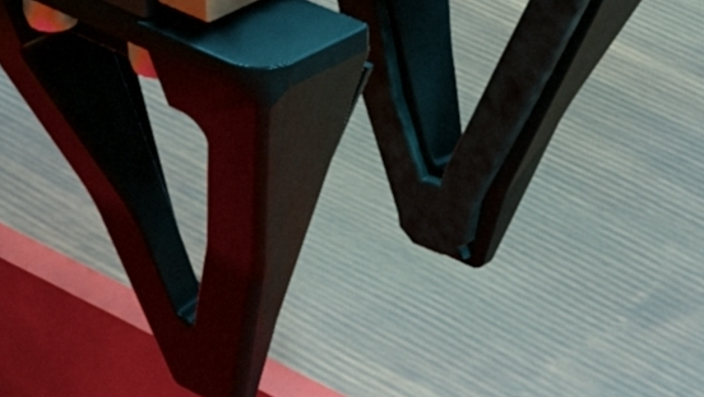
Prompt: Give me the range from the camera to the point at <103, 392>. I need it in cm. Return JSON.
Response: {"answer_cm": 61.1}

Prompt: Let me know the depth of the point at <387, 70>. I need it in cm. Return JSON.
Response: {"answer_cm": 57.6}

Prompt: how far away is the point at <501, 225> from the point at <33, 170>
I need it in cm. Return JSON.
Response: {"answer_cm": 17.3}

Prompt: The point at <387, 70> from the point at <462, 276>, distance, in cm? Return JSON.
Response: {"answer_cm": 12.2}

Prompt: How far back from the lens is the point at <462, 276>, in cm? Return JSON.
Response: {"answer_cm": 69.2}

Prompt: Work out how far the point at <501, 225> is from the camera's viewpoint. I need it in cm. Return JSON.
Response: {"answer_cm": 57.5}

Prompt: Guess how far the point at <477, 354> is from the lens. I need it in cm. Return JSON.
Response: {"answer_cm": 66.8}

